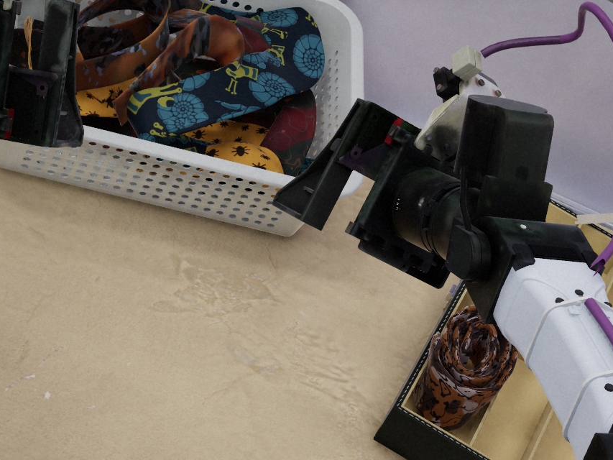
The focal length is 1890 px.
The dark blue patterned tie at 254,80 is at a depth of 5.6 ft.
Looking through the camera, the white plastic basket at 8,153 is about 5.4 ft away.
The distance of the white plastic basket at 8,153 from the surface at 200,284 is about 0.7 ft.
